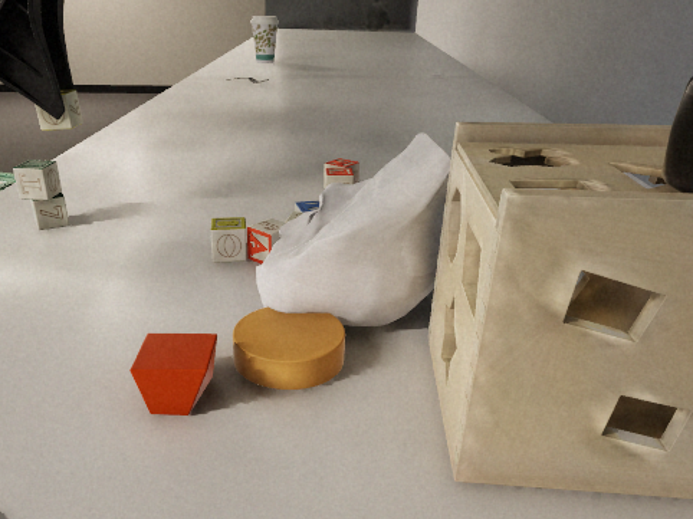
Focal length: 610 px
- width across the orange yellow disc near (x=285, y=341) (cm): 6.7
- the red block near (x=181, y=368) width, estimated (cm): 4.5
